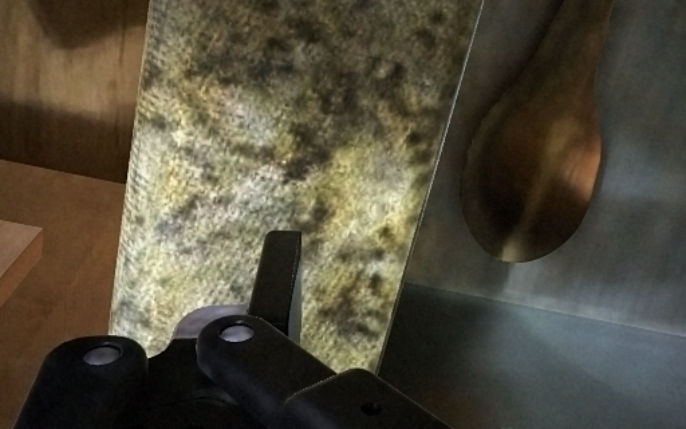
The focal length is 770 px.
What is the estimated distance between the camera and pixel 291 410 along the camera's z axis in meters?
0.094

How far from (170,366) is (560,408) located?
0.264 meters

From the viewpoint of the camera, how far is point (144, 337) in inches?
10.29

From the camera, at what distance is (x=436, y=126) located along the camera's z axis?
9.26 inches

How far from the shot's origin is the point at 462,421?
315 millimetres

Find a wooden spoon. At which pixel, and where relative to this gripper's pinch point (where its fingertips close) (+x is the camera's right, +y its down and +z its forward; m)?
(525, 161), offset (0.058, -0.035, 0.221)

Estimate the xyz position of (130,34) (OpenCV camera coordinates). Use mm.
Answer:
(-290, -246, 1058)

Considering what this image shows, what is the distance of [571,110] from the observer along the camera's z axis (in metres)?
0.377

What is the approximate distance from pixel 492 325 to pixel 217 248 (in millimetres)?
196

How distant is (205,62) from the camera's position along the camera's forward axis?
226mm

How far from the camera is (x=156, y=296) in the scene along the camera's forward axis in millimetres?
256

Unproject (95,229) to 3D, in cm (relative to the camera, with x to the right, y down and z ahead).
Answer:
(-28.6, 1.8, 89.8)

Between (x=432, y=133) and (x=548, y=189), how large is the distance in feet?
0.580

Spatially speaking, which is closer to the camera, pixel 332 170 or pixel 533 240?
pixel 332 170

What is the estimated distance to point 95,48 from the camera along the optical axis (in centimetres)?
106.5

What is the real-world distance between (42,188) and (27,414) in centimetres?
93.6

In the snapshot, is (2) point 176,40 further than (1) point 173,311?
No

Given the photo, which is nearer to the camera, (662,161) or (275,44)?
(275,44)
